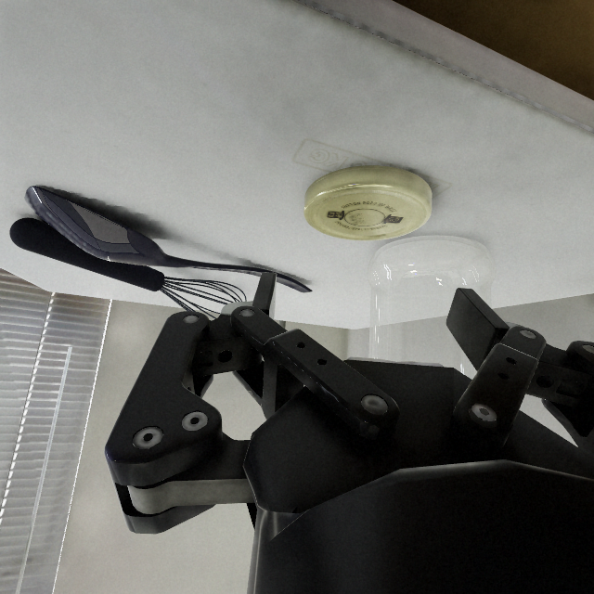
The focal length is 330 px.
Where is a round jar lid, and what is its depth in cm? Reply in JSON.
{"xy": [344, 204], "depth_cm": 16.6}
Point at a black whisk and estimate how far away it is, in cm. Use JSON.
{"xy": [33, 237], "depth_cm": 23.6}
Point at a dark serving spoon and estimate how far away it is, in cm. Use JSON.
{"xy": [91, 238], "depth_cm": 21.2}
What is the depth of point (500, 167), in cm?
14.3
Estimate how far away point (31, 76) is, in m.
0.12
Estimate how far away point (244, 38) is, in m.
0.10
